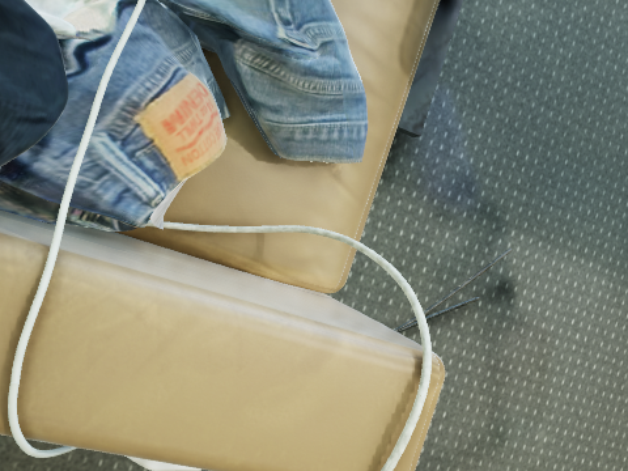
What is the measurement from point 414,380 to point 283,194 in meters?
0.269

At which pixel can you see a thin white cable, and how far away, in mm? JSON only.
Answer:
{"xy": [89, 123], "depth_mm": 358}

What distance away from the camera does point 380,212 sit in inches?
45.23

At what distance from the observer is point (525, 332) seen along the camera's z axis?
1.276 metres

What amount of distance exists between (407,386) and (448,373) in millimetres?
875

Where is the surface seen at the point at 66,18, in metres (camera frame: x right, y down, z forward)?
(-0.179, -0.156, 0.432)

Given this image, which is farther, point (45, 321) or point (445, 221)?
point (445, 221)

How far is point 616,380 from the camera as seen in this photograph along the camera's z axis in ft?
4.484

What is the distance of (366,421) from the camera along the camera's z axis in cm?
39.0

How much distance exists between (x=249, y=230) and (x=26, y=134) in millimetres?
257

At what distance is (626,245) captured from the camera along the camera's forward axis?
4.413ft

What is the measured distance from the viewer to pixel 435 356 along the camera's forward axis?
424 millimetres

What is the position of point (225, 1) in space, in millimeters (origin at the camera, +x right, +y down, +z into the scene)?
(-70, -186, 470)

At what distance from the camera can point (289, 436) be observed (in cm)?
37.5

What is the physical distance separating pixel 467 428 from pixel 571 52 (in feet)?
2.788

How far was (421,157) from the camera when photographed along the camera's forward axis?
3.831ft

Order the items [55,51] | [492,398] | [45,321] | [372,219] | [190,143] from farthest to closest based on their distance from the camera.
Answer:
[492,398]
[372,219]
[190,143]
[55,51]
[45,321]

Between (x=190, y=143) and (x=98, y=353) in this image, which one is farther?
(x=190, y=143)
